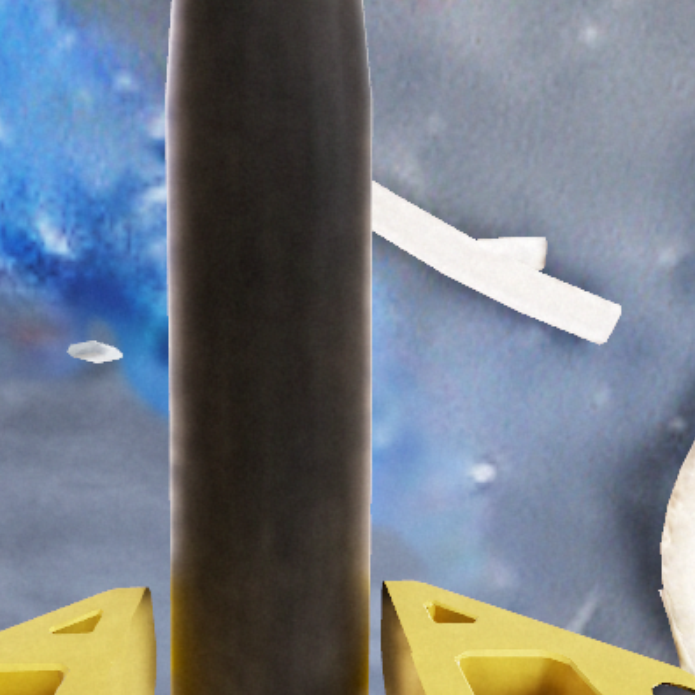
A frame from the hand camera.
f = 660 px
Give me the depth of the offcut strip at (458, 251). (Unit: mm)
147 millimetres.

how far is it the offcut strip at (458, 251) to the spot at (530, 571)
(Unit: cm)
8.6 centimetres.

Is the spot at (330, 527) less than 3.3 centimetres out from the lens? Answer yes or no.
No.

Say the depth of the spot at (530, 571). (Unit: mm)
181 millimetres.

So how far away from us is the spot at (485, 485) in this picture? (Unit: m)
0.171 metres.

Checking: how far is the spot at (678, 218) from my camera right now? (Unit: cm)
15.7 centimetres.

